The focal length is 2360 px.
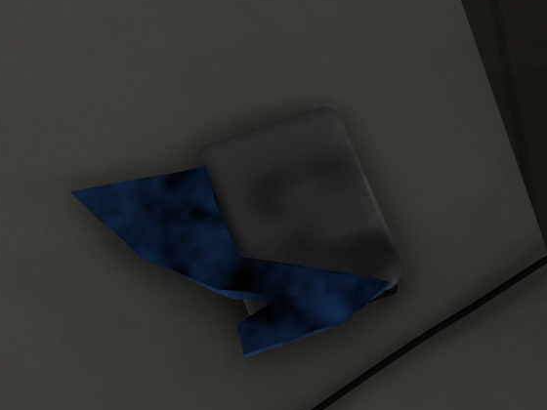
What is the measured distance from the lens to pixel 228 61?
1138 mm

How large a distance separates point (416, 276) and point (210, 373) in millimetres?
105

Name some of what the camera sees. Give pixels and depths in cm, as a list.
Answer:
- grey box (330, 242): 105.5 cm

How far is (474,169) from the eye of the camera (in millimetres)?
1107

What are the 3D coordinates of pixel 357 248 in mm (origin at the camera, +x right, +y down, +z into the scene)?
(38, 19, 1053)

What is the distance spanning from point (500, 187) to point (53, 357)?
0.729 feet

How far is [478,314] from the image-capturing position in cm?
107.4

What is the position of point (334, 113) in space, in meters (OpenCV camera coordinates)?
(0.028, -0.042, 1.086)

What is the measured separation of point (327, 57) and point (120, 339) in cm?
17.4

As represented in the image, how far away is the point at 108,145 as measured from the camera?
112.0cm

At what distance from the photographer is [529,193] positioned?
74.76 inches

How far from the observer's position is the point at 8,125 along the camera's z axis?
3.698ft

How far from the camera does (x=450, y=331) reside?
1.071 metres

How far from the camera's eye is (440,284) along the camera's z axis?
1082 millimetres
